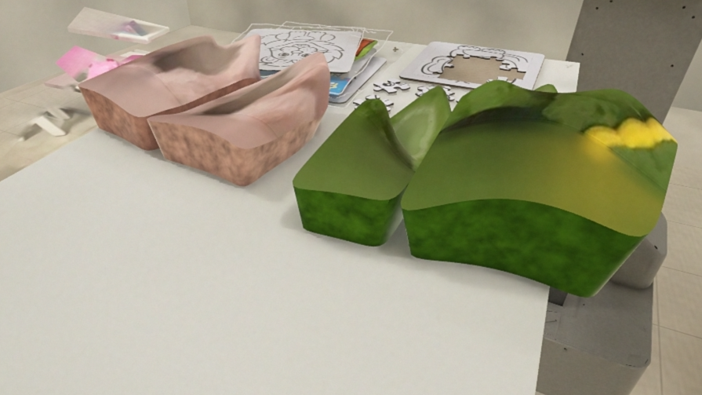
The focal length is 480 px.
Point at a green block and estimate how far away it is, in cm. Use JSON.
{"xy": [558, 174], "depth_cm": 24.2}
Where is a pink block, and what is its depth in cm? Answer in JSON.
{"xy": [214, 145], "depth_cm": 34.0}
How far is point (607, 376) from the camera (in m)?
1.07
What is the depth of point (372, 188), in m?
0.27
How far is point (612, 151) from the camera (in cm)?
24.6
